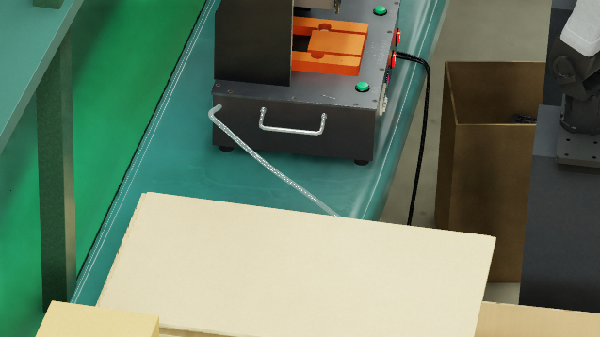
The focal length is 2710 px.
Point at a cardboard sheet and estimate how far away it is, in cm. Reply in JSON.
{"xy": [423, 311], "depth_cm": 354.6}
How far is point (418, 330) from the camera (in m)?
3.510
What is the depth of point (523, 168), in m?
4.792
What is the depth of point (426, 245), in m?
3.668
